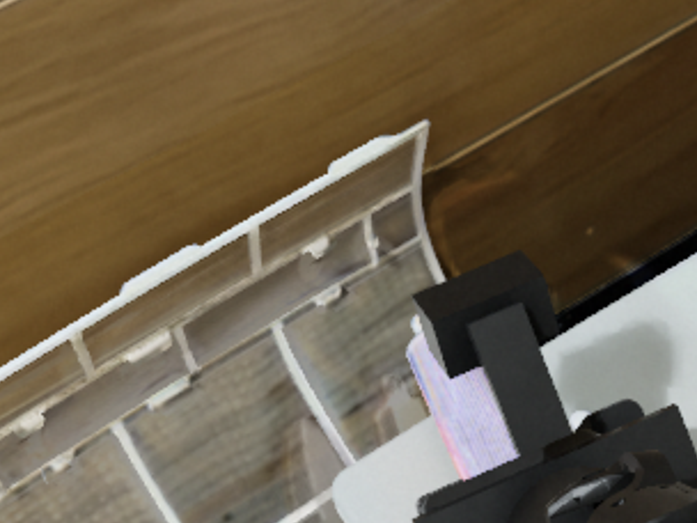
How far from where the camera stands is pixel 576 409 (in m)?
0.73

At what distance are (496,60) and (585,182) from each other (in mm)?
121

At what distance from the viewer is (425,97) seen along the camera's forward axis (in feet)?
2.60

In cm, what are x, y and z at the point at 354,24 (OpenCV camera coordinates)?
(0.3, -10.6, 74.2)

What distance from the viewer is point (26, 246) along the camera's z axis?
0.72 meters

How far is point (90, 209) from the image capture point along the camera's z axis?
727mm

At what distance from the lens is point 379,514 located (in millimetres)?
716

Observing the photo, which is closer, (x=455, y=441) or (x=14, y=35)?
(x=14, y=35)

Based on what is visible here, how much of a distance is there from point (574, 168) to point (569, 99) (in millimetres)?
49

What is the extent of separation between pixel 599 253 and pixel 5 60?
402 millimetres

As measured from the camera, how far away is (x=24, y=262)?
2.379ft

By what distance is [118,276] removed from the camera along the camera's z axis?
75.8 cm

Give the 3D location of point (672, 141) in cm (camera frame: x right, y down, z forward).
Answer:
(18.0, -6.7, 91.5)

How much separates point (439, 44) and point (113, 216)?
17.2 centimetres

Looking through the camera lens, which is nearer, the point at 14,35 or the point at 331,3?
the point at 14,35

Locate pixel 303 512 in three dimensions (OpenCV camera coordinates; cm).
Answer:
(-2.3, 12.7, 84.6)

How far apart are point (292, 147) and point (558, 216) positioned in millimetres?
196

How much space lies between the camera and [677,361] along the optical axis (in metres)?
0.74

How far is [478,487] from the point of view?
59.4 centimetres

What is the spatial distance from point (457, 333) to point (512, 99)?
0.29 metres
